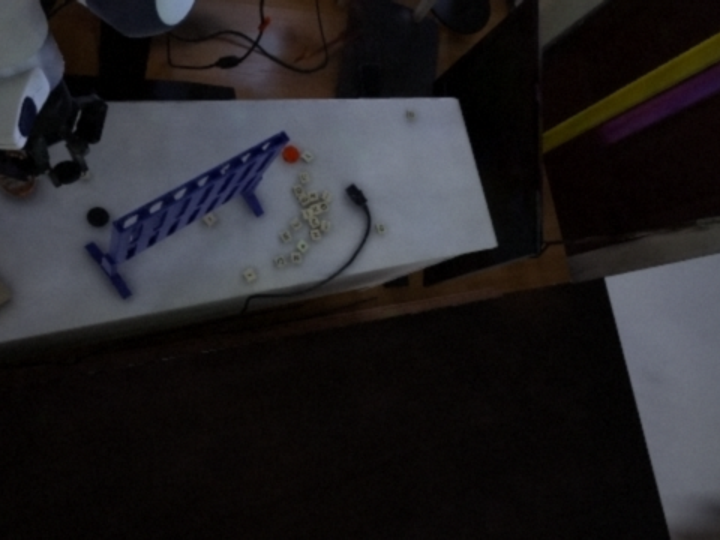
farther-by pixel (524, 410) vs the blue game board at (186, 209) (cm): 119.8
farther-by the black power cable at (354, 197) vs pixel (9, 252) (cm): 25.7
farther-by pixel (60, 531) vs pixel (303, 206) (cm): 24.3
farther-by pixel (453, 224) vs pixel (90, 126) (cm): 53.8
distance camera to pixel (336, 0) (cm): 188.3
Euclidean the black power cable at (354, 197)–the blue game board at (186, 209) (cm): 38.6
